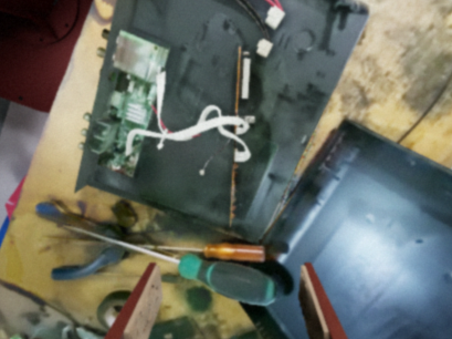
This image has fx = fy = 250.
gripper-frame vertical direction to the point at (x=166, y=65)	up
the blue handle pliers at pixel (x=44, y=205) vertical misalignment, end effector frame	34 millimeters down
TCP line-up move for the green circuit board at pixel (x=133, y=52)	94 millimeters left; 132 millimeters up
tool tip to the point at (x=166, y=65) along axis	161 millimeters
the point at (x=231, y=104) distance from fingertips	182 millimeters
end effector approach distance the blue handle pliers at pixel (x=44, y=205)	159 millimeters
